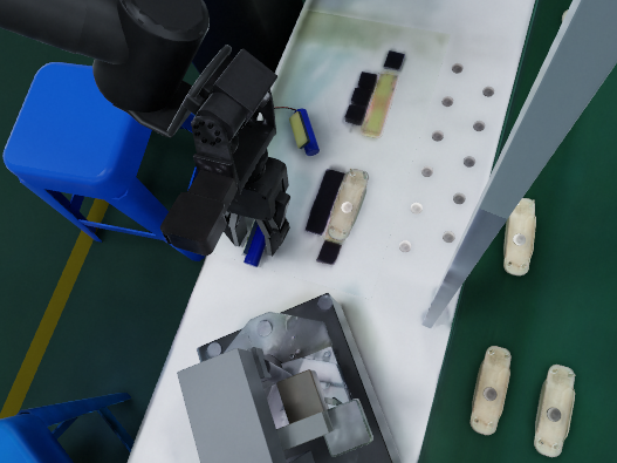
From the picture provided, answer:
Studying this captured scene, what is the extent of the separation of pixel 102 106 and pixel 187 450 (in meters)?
0.79

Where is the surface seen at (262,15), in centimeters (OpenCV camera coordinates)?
(-6.6, -31.4, 75.6)

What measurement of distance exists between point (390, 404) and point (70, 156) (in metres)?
0.86

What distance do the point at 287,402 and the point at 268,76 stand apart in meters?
0.30

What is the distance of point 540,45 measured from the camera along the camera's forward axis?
0.69 m

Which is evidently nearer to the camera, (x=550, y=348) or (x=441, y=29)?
(x=550, y=348)

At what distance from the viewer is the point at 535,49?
0.69m

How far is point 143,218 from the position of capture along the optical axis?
47.44 inches

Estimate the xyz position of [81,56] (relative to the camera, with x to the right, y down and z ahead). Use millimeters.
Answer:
(-754, -579, 1749)

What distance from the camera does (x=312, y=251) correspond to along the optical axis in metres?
0.66

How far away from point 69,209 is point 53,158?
325 millimetres

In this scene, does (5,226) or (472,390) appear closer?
(472,390)

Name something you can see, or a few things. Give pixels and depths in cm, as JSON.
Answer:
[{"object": "stool", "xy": [67, 156], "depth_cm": 109.5}, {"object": "grey metal post", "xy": [566, 67], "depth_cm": 11.2}, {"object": "black block", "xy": [330, 177], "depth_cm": 67.9}]

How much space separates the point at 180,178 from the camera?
154.0 cm

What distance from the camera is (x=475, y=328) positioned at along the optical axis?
23.61 inches

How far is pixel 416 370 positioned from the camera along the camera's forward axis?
0.59 metres

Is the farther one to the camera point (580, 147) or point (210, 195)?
point (580, 147)

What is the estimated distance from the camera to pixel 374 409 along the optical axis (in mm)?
521
